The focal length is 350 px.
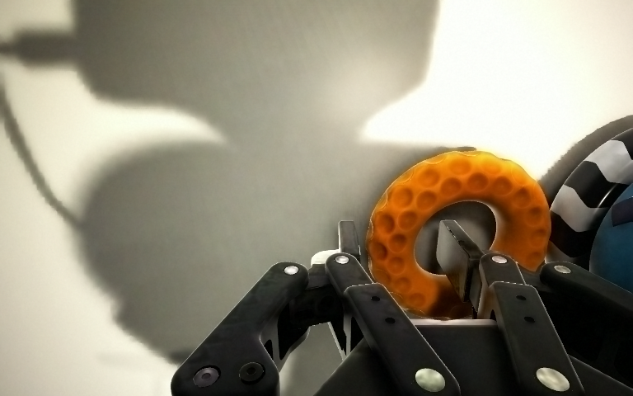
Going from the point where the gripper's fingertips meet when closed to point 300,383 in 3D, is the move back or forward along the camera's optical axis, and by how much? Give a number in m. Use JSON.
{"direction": "forward", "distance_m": 0.037}

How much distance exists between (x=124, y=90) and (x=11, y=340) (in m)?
0.154

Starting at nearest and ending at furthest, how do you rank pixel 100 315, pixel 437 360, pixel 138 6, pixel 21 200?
1. pixel 437 360
2. pixel 138 6
3. pixel 21 200
4. pixel 100 315

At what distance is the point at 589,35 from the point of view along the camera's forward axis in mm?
152

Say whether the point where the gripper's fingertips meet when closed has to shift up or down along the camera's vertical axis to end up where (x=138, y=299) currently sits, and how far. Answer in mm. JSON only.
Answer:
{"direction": "down", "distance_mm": 35}

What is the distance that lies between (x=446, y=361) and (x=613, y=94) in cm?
15.8

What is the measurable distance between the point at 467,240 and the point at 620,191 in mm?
70

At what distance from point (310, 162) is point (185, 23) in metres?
0.078

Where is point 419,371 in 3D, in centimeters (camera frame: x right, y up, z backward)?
(2.1, -3.6, -7.2)

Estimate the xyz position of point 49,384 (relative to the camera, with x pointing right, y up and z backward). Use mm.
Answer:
(-153, -107, -199)

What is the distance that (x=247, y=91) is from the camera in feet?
0.499

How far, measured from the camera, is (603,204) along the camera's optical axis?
149 millimetres

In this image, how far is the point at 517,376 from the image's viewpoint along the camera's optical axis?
73mm

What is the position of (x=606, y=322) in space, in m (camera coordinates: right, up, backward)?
(0.091, -0.039, -0.109)

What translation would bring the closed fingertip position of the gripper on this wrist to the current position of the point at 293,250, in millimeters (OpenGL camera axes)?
(-50, -8, -7)

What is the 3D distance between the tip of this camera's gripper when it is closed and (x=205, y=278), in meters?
0.100

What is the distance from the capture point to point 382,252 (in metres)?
0.160

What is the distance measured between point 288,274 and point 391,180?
0.255 ft

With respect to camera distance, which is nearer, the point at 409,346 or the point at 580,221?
the point at 409,346

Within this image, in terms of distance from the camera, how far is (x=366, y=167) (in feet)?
0.545

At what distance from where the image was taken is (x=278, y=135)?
0.522 feet

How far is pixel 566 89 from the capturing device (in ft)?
0.521

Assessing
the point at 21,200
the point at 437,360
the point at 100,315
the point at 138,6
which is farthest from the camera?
the point at 100,315

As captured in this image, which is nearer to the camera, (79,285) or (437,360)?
(437,360)

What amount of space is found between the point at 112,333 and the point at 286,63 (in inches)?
6.70

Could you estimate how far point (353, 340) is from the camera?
0.102 meters

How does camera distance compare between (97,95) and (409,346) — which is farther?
(97,95)
